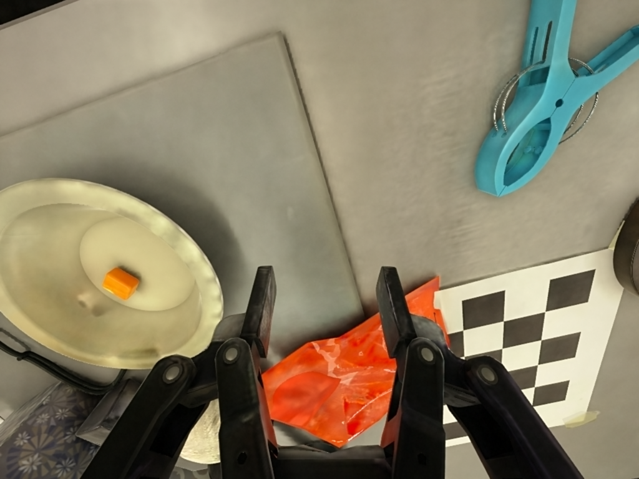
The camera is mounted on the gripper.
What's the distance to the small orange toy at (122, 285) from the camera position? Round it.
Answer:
19 cm
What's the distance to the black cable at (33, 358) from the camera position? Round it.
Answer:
23 cm
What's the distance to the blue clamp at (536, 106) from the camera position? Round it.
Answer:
14 cm
